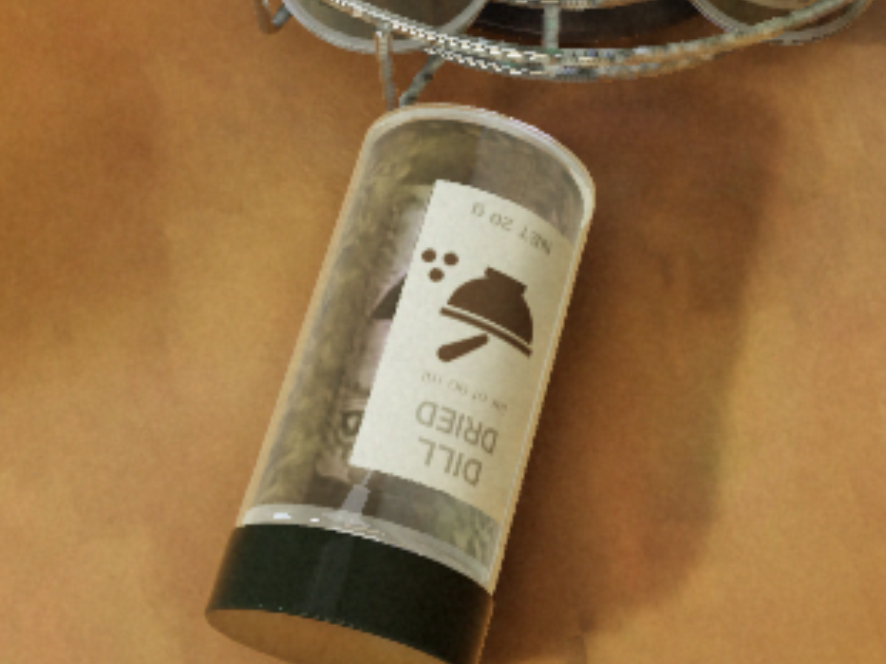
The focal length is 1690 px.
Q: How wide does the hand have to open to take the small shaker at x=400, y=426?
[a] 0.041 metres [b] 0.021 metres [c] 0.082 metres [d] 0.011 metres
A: [a] 0.041 metres
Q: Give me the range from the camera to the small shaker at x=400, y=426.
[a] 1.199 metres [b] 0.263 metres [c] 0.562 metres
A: [b] 0.263 metres
